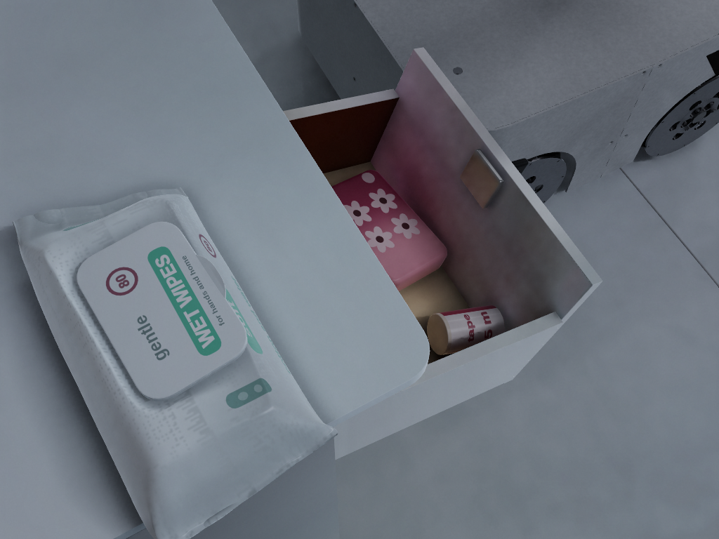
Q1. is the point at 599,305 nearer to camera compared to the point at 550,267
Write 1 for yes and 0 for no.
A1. 0

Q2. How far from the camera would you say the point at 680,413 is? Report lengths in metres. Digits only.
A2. 1.23

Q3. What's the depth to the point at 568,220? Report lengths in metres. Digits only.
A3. 1.37

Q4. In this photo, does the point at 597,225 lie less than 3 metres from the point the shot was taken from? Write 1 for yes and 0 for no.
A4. 1

